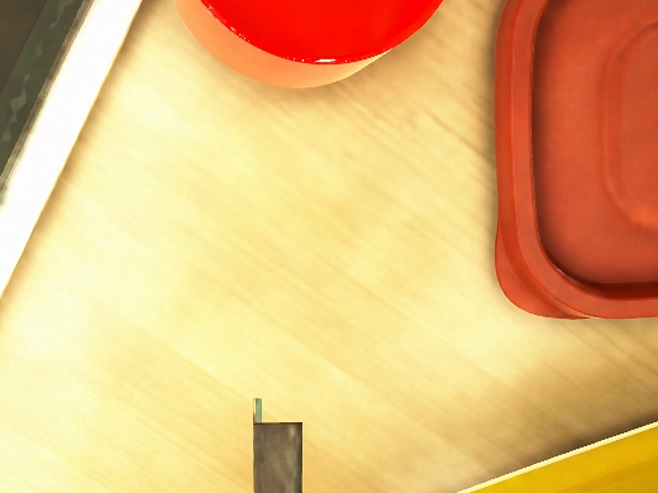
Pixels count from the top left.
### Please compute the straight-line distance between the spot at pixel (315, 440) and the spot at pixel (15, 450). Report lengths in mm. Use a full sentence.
Between the spot at pixel (315, 440) and the spot at pixel (15, 450), the distance is 99mm.

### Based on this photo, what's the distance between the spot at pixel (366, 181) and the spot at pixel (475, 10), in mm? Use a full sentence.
The distance separating the spot at pixel (366, 181) and the spot at pixel (475, 10) is roughly 59mm.

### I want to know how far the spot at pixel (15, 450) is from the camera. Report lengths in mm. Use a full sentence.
The estimated depth of the spot at pixel (15, 450) from the camera is 249mm.

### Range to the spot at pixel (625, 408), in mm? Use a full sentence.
The spot at pixel (625, 408) appears at a camera distance of 262mm.

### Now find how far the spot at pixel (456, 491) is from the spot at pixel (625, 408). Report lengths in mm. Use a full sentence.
Measured point to point, the spot at pixel (625, 408) and the spot at pixel (456, 491) are 61mm apart.

